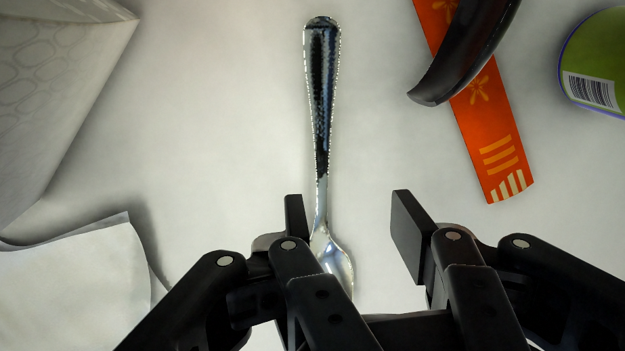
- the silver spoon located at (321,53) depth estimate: 7.9 inches.
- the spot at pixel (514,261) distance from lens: 4.8 inches.
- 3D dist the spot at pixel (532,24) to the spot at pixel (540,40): 0.4 inches.
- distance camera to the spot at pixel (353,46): 8.0 inches.
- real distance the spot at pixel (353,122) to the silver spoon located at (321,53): 1.5 inches.
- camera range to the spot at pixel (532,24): 8.2 inches.
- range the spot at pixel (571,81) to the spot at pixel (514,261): 5.2 inches.
